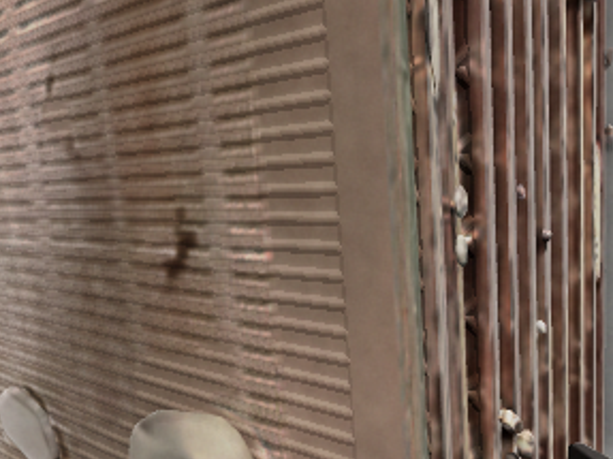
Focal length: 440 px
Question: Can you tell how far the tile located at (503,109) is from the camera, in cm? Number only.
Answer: 10.8

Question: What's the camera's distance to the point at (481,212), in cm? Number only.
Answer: 10.8

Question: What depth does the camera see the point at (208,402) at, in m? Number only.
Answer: 0.143

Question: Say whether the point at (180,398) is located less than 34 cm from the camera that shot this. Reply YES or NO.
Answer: YES

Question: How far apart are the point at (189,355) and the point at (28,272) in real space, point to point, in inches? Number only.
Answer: 3.7

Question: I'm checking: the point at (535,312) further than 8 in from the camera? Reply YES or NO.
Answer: NO

